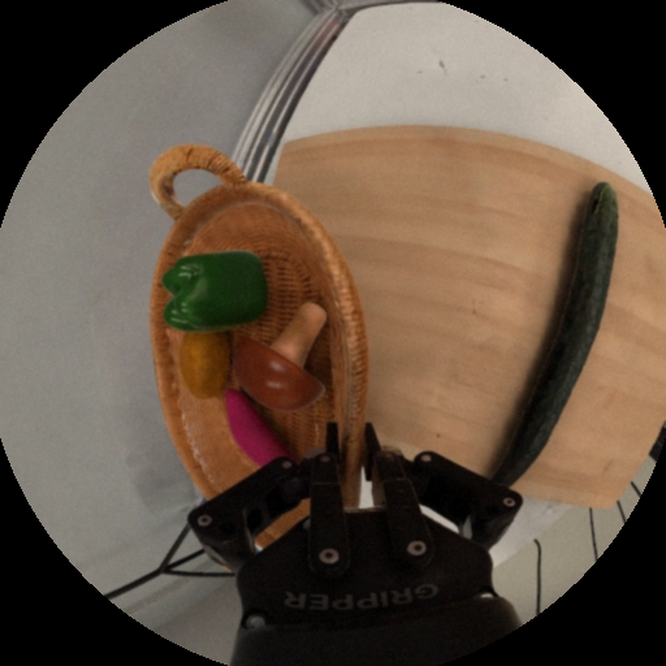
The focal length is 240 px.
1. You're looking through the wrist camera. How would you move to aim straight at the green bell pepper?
left 9.8 cm and up 9.1 cm
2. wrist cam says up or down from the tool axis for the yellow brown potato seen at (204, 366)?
up
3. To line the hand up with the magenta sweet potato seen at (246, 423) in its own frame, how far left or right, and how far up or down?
left 9.5 cm and down 2.6 cm
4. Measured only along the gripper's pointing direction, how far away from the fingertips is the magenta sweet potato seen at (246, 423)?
roughly 5.6 cm
